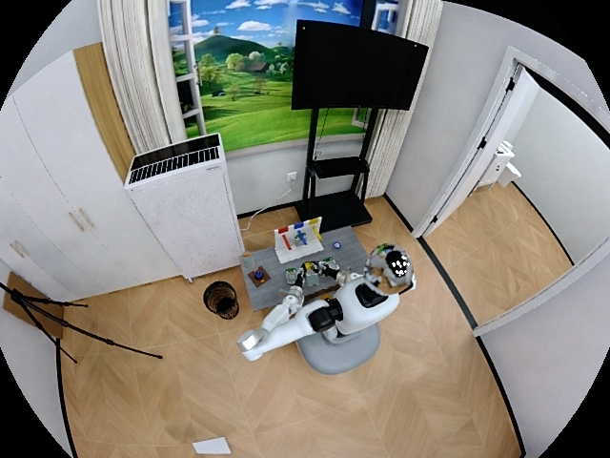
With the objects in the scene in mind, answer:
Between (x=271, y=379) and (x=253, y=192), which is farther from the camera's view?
(x=253, y=192)

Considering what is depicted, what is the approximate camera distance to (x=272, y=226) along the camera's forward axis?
6.992 ft

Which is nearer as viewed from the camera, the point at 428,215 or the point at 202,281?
the point at 202,281

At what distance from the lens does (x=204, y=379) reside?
1244 millimetres

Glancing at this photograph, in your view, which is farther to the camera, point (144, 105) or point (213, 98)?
point (213, 98)

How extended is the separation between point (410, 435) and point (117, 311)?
8.511ft

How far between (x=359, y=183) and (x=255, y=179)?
1046 millimetres

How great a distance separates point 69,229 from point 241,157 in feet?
4.544

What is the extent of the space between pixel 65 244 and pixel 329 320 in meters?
1.746

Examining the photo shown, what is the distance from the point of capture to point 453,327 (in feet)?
5.229

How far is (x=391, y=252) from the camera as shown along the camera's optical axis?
2.153 ft

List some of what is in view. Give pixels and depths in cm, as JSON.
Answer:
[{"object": "tv stand", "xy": [368, 61], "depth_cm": 108.5}, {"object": "white appliance", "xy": [193, 222], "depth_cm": 124.1}, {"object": "wardrobe door", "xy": [83, 286], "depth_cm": 123.9}, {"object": "display rack", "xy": [286, 236], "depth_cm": 155.7}]

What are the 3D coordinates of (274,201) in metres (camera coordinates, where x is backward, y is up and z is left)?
(-2.171, 0.265, 0.302)

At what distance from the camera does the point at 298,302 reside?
1.164m

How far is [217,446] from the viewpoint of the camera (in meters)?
0.929

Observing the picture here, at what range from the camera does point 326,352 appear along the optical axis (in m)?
1.240

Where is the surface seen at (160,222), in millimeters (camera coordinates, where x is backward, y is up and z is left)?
(-1124, 36, 839)

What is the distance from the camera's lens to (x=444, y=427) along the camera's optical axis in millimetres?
1037
